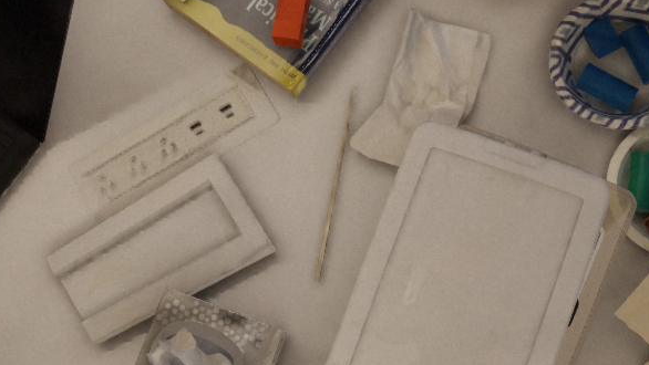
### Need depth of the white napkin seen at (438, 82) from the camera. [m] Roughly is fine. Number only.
1.4

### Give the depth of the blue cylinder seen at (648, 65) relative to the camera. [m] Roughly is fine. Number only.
1.3

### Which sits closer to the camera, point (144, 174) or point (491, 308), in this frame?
point (491, 308)

